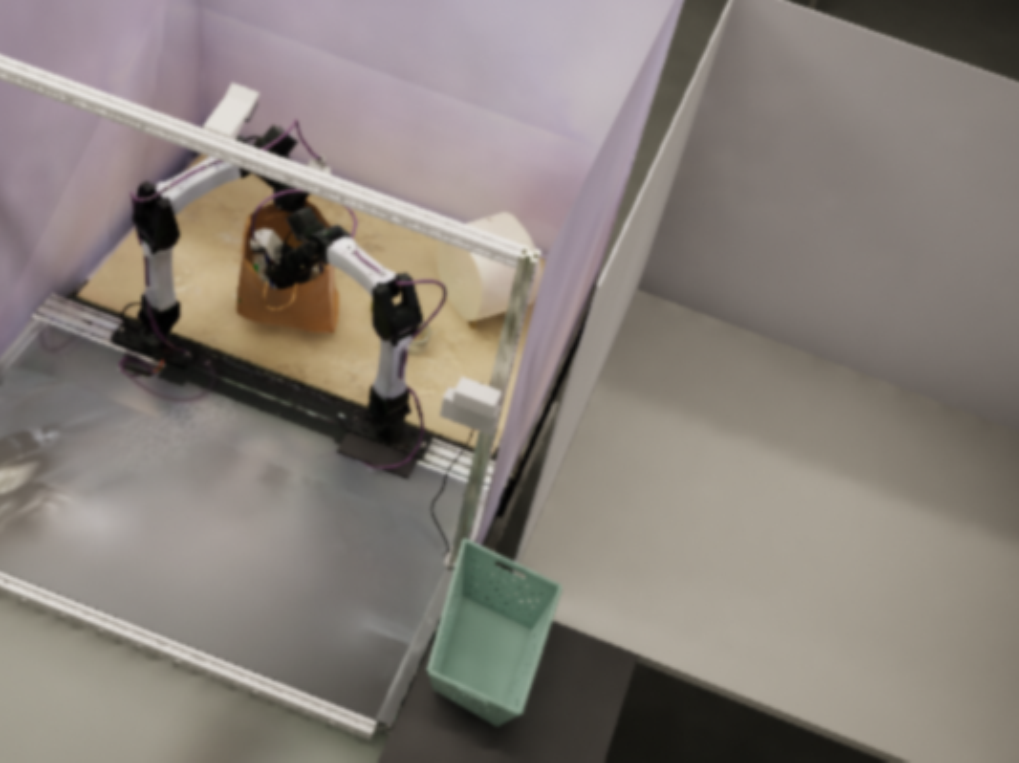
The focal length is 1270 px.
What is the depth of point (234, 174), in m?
2.820
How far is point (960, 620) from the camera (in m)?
2.993
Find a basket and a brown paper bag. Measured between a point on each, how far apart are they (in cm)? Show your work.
Basket: pixel (501, 651), depth ≈ 271.4 cm
Brown paper bag: pixel (264, 301), depth ≈ 288.0 cm
Difference across the image ≈ 93.0 cm
Depth difference = 288.0 - 271.4 = 16.6 cm
Total distance = sqrt(difference across the image^2 + depth difference^2) = sqrt(93.0^2 + 16.6^2) = 94.5 cm
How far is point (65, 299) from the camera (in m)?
3.123
